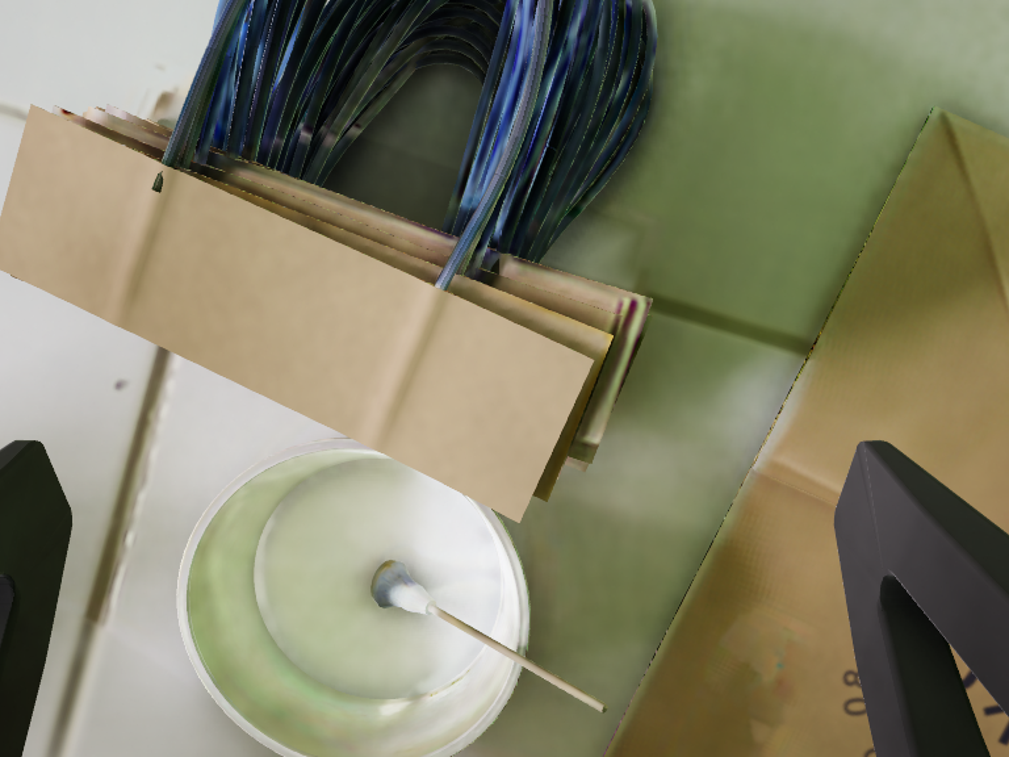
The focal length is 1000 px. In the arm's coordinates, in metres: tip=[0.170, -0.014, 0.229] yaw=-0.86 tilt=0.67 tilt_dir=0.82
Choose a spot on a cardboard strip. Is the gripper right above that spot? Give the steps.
Cardboard strip: at (251, 264)
Spot straight below the gripper: (519, 390)
Error right in the picture ≈ -0.069 m
Error up in the picture ≈ 0.032 m
Picture right, in the arm's axes = (cos(yaw), sin(yaw)) = (cos(-0.86), sin(-0.86)) = (0.652, -0.758)
Picture up, in the arm's axes = (-sin(yaw), cos(yaw)) = (0.758, 0.652)
Move = error right × picture right + error up × picture up = -0.069 × (0.652, -0.758) + 0.032 × (0.758, 0.652) = (-0.021, 0.073) m
Goal = tip + move = (0.170, -0.014) + (-0.021, 0.073) = (0.149, 0.059) m
Length of the move = √((-0.021)² + 0.073²) = 0.076 m
Lined up (within 0.02 m)? 0.076 ≥ 0.02, so no
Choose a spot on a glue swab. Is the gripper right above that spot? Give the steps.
Glue swab: at (396, 581)
Spot straight below the gripper: (519, 390)
Error right in the picture ≈ -0.046 m
Error up in the picture ≈ -0.070 m
Picture right, in the arm's axes = (cos(yaw), sin(yaw)) = (cos(-0.86), sin(-0.86)) = (0.652, -0.758)
Picture up, in the arm's axes = (-sin(yaw), cos(yaw)) = (0.758, 0.652)
Move = error right × picture right + error up × picture up = -0.046 × (0.652, -0.758) + (-0.070) × (0.758, 0.652) = (-0.083, -0.011) m
Goal = tip + move = (0.170, -0.014) + (-0.083, -0.011) = (0.087, -0.025) m
Length of the move = √((-0.083)² + (-0.011)²) = 0.084 m
Lined up (within 0.02 m)? 0.084 ≥ 0.02, so no
